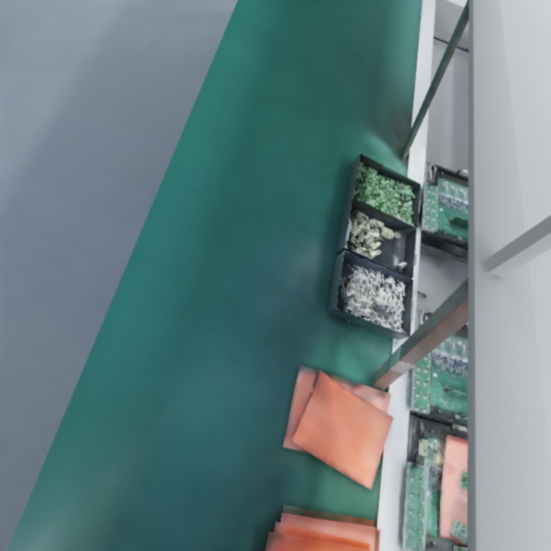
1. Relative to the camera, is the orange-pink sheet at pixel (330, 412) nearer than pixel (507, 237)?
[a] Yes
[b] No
b
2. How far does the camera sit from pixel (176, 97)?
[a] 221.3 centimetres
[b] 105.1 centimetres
a
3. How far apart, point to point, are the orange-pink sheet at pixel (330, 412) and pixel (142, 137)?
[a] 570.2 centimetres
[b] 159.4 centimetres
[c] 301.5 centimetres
b
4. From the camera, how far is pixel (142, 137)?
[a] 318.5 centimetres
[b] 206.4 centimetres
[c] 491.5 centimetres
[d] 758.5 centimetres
b
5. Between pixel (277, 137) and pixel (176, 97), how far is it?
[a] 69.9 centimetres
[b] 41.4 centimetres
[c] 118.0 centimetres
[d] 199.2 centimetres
c
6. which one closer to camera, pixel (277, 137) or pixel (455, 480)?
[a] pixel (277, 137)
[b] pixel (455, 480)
b
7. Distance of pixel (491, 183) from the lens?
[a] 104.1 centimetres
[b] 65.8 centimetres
b
